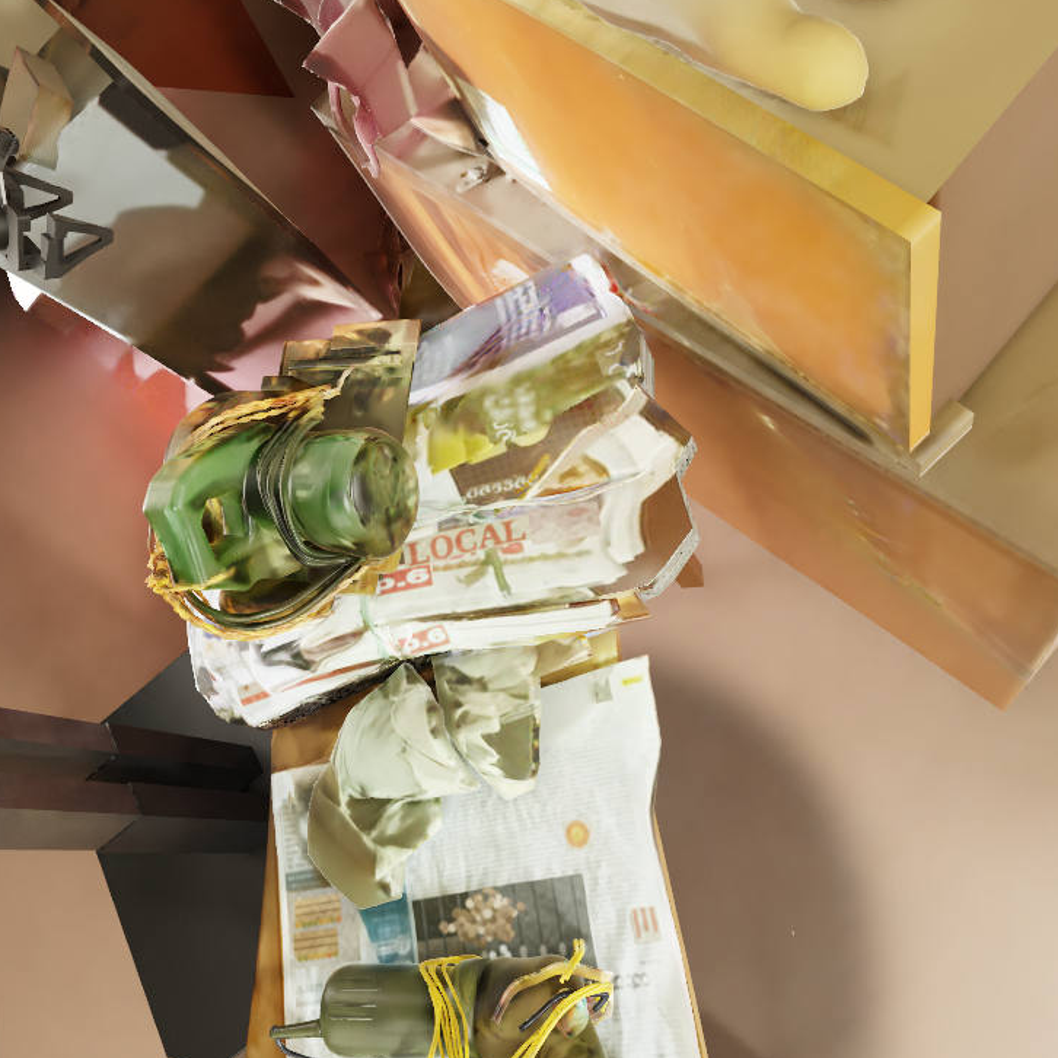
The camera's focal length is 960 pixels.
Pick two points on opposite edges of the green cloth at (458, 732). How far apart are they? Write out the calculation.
Physical size ≈ 34.0 cm
Endpoints: (309, 856), (578, 635)
Size in the image = √((578 - 309)² + (856 - 635)²) = 348 px
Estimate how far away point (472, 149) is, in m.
1.127
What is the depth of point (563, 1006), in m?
0.710
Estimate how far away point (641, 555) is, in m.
0.871
